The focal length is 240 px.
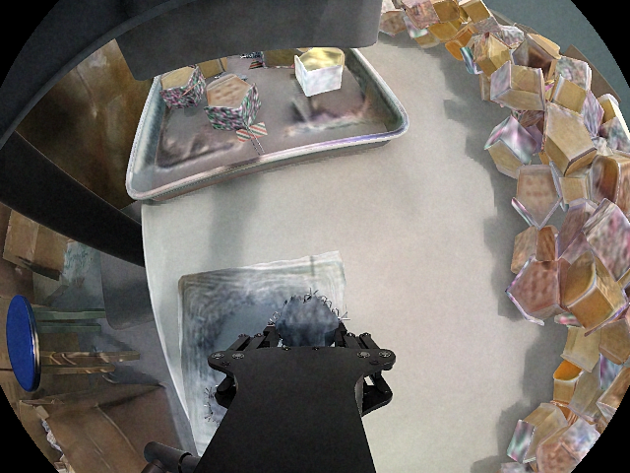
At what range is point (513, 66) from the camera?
0.167 meters

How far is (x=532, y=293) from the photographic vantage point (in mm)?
173

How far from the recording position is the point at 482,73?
29.2 centimetres

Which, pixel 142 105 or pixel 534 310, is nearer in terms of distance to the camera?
pixel 534 310

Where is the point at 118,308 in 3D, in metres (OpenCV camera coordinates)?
(-0.706, 0.260, 0.632)

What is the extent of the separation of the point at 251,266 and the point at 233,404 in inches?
6.66

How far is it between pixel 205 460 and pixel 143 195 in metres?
0.248

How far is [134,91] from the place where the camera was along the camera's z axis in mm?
525

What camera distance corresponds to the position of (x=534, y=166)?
0.640 feet

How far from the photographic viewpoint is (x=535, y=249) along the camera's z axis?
188mm

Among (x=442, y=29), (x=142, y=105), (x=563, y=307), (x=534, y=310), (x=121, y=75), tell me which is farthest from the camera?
(x=142, y=105)

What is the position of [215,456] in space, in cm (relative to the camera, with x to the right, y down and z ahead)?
(-2.5, 5.4, 3.8)

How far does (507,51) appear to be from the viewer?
0.703ft

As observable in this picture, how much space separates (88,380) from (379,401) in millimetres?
1557

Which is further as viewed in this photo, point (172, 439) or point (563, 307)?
point (172, 439)

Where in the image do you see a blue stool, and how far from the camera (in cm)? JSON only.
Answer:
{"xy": [90, 360], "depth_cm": 51.7}

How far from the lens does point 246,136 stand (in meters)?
0.270

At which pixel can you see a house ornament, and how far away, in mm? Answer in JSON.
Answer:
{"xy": [242, 103], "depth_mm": 236}

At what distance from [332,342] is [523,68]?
0.365m
